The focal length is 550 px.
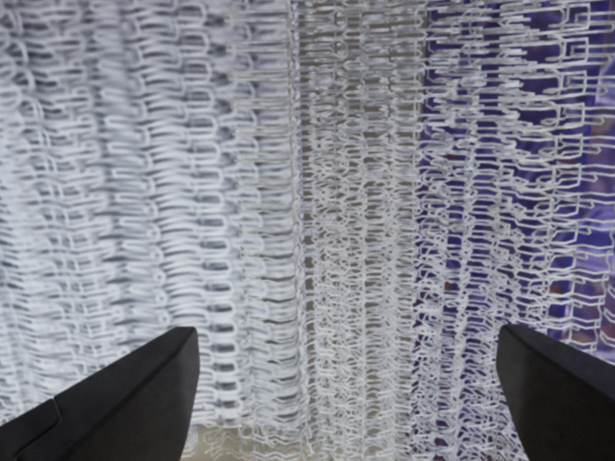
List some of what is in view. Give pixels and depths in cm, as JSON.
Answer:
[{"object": "white wire coil", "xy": [258, 107], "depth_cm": 16.8}]

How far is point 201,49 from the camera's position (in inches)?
6.71

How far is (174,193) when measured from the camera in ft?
0.617

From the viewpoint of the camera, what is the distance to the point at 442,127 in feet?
0.569

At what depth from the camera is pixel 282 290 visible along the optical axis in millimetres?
196

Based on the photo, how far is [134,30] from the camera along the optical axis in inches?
6.66

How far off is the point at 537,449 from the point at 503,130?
0.098 meters

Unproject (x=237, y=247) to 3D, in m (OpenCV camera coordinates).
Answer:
(-0.025, 0.006, 0.194)

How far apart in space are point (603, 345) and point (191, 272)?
0.144 meters

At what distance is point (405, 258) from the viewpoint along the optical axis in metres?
0.170

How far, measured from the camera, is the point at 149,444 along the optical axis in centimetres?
8.2

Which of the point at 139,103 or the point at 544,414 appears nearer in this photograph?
the point at 544,414

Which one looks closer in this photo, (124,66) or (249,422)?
(124,66)

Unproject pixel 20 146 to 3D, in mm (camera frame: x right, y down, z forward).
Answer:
(-94, -28, 179)

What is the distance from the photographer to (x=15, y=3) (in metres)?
0.165

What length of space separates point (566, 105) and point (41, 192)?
16.6 centimetres

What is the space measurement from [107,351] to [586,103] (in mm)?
182

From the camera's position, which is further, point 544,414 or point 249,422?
point 249,422
